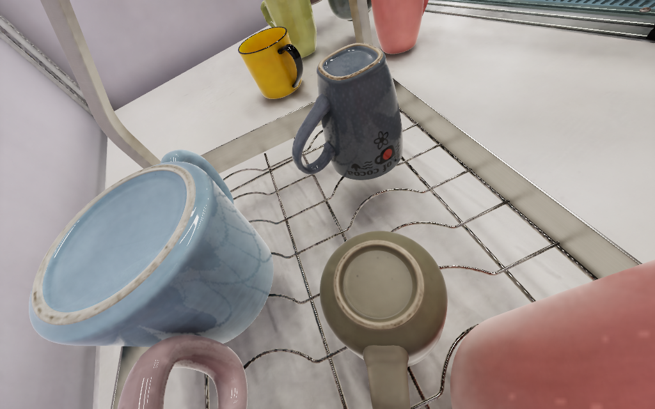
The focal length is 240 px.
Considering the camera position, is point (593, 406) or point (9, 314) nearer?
point (593, 406)

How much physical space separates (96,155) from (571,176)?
32.77 inches

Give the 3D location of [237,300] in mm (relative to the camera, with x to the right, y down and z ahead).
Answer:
(-54, 58, 146)

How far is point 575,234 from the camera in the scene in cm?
13.8

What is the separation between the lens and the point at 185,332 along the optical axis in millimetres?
129

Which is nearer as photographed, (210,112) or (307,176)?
(307,176)

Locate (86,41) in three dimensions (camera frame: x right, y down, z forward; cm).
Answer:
(-59.8, -40.6, 60.5)

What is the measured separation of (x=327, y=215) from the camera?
10.81 inches

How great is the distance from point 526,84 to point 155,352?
1.442 feet

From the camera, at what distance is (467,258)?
209 mm

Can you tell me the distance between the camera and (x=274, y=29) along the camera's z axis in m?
0.430

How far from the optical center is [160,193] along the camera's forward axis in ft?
0.456

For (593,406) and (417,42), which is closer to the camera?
(593,406)

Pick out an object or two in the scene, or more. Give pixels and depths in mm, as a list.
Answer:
- silver dish rack (534, 203): 155 mm
- grey cup (361, 141): 186 mm
- yellow cup (284, 71): 417 mm
- small olive brown cup (360, 307): 109 mm
- light blue cup (132, 275): 109 mm
- mauve cup (234, 386): 135 mm

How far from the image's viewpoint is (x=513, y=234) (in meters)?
0.210

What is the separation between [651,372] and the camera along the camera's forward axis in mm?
34

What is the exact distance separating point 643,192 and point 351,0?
30.0 centimetres

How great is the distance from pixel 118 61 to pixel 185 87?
0.723ft
